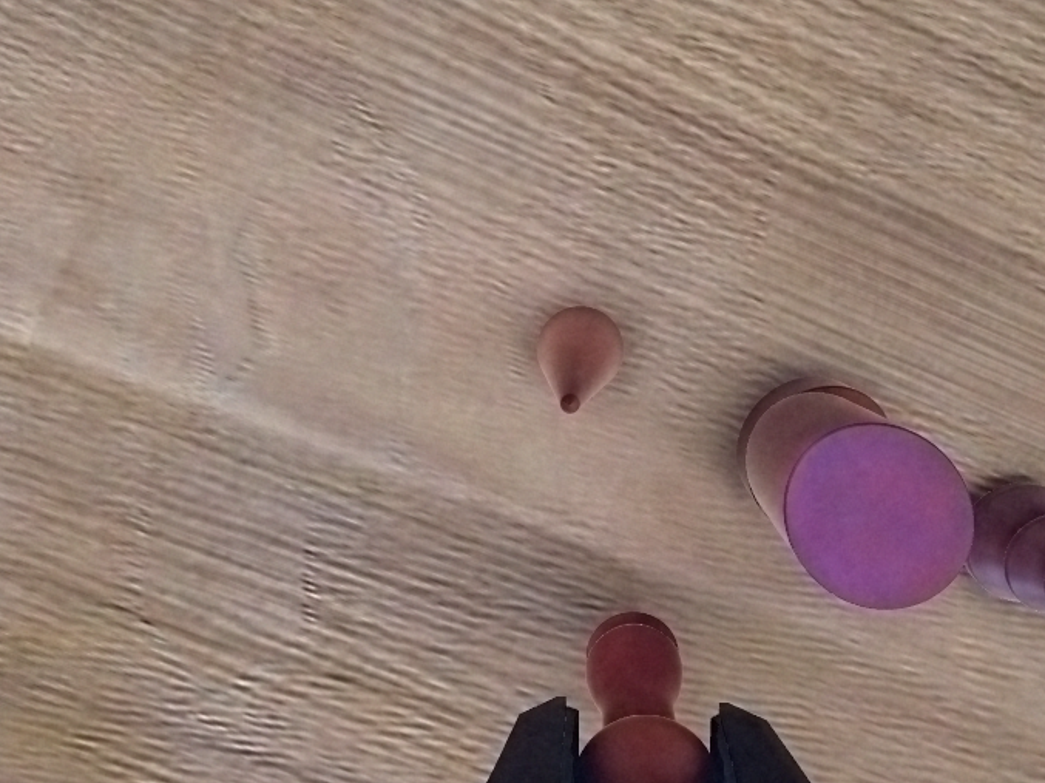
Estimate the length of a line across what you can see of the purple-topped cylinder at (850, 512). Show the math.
Physical size ≈ 3.7 cm
Edge pixels: (816, 582), (895, 423)
Size in pixels = √((895 − 816)² + (582 − 423)²) = 178 px
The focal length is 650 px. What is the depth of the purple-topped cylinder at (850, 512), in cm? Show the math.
Depth = focal length × physical size / size in pixels = 650 × 3.7 / 178 = 13.5 cm
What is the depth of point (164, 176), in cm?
17.7
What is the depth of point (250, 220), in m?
0.179
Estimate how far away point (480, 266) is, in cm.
18.1
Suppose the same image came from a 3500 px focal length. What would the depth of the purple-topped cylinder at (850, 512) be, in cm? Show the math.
Depth = focal length × physical size / size in pixels = 3500 × 3.7 / 178 = 72.8 cm
